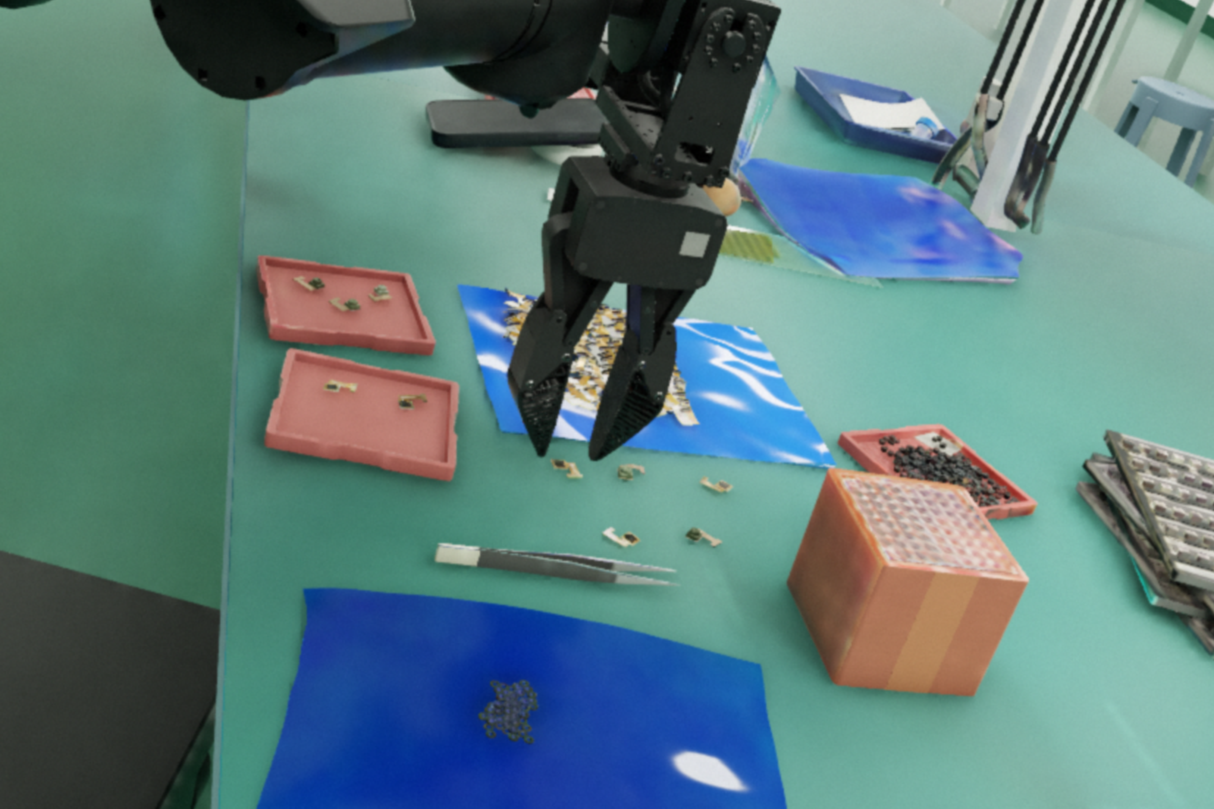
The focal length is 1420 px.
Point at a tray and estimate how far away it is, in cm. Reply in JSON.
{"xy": [316, 320], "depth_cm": 88.6}
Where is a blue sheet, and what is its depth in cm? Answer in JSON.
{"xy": [382, 690], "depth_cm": 61.5}
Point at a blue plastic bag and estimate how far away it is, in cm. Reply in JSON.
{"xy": [868, 237], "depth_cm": 133.9}
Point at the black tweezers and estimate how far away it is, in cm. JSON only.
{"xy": [507, 558], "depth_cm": 72.0}
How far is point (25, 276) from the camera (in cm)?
233.2
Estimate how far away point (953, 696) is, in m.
0.743
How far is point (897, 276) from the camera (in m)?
1.273
